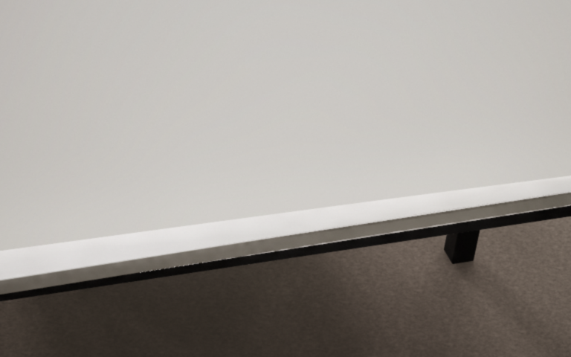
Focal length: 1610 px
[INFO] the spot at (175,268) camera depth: 2.23 m.
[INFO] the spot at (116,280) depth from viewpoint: 2.21 m.
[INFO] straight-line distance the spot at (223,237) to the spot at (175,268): 0.09 m.
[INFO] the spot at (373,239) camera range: 2.32 m.
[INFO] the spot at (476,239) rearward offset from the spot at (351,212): 1.05 m.
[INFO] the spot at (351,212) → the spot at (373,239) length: 0.08 m.
